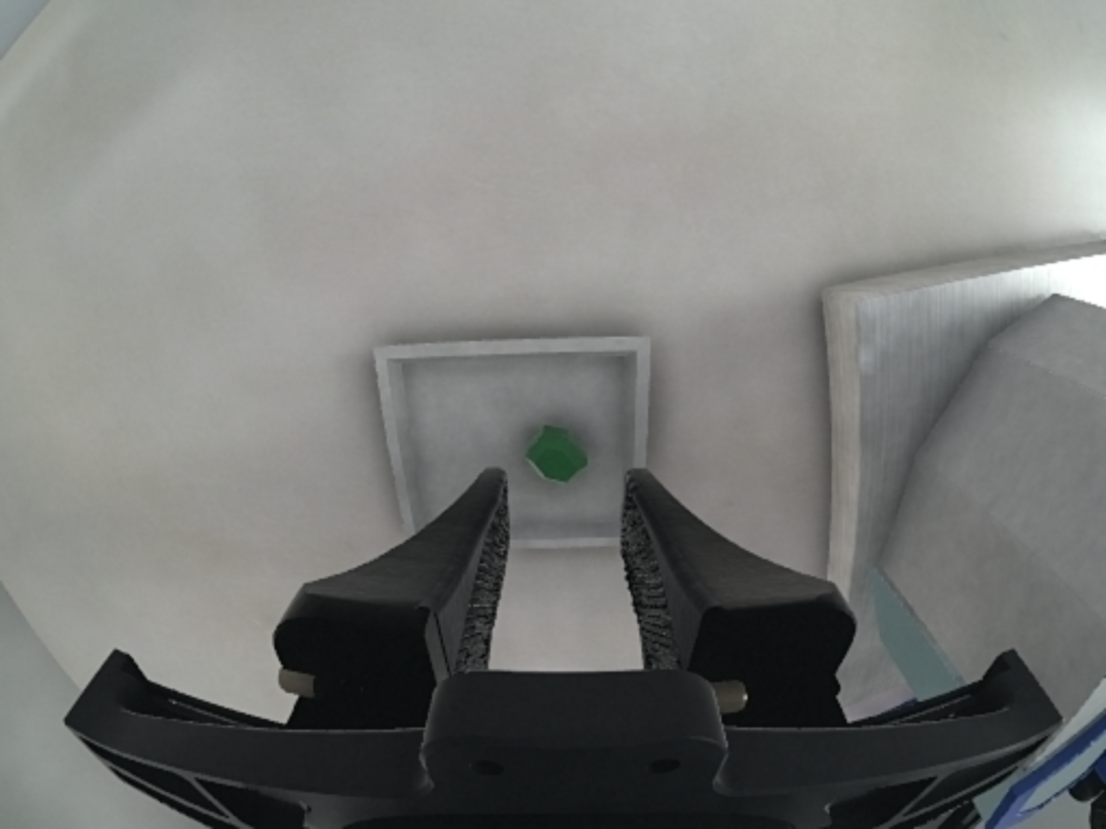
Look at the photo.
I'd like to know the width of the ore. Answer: approximately 1.7 centimetres
